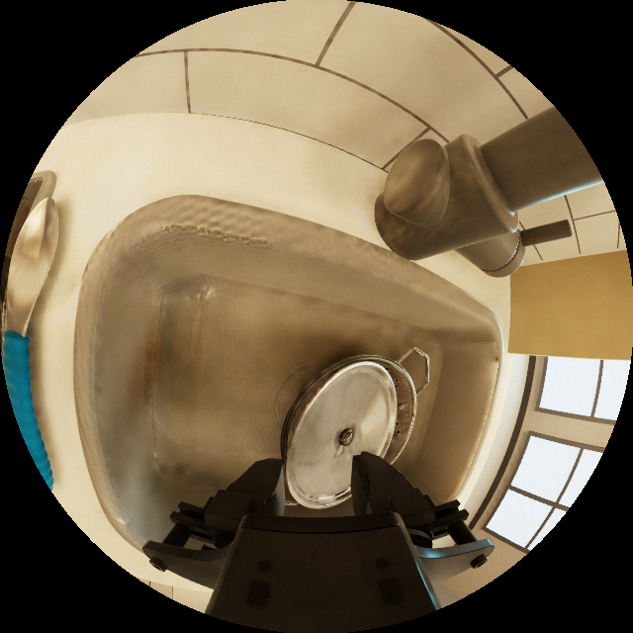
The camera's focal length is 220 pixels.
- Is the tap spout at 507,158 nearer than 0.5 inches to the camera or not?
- no
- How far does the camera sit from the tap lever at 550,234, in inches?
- 1.9 inches
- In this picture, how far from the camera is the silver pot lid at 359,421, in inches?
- 4.9 inches
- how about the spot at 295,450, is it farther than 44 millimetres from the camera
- yes
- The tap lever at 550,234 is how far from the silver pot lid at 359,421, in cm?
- 14.4 centimetres
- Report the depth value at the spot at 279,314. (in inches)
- 5.4 inches
